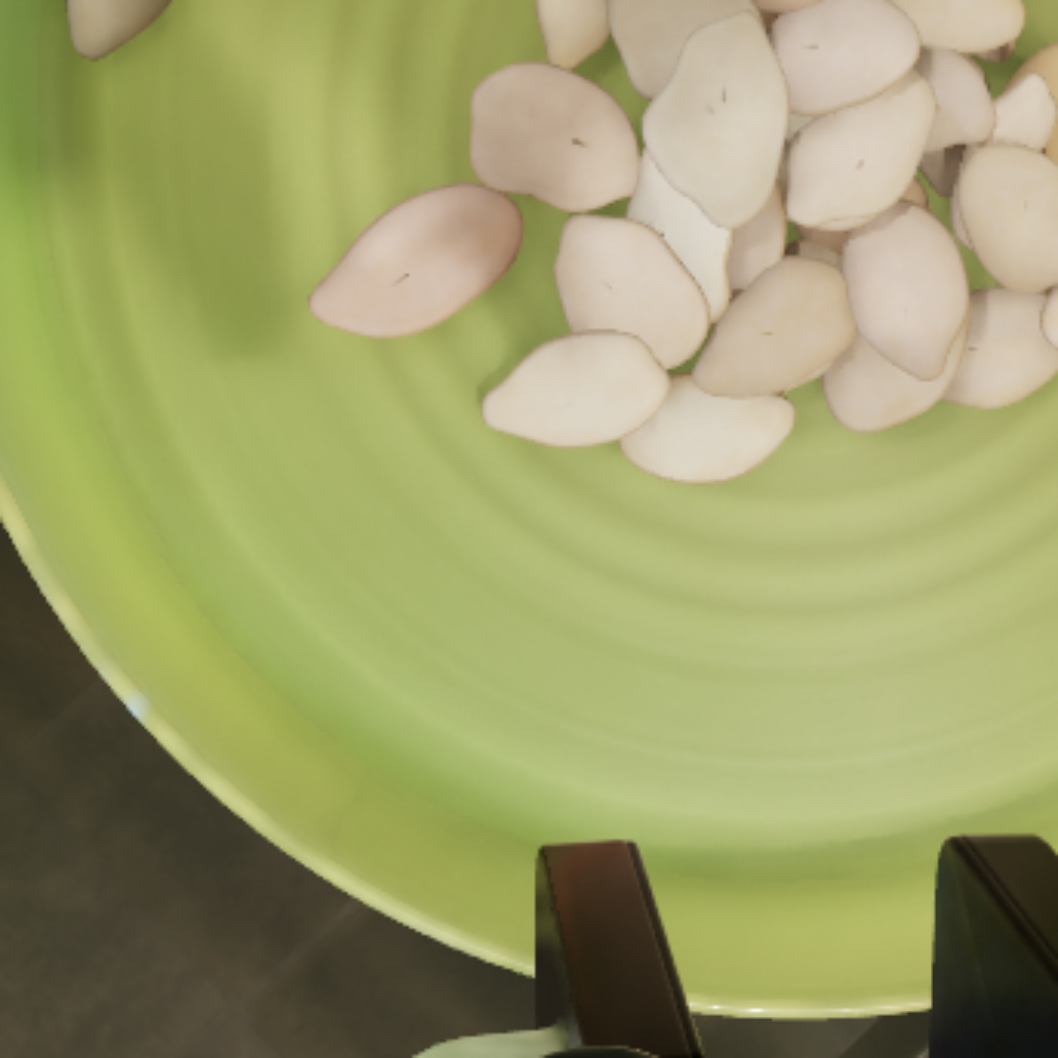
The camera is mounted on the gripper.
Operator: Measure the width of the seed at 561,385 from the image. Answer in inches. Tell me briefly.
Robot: Best guess: 0.5 inches.
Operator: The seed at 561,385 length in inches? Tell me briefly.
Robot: Probably 0.8 inches.
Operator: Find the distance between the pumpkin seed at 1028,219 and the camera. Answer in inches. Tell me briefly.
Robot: Roughly 9.1 inches.
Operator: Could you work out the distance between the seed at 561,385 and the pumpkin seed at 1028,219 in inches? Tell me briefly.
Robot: ~2.0 inches
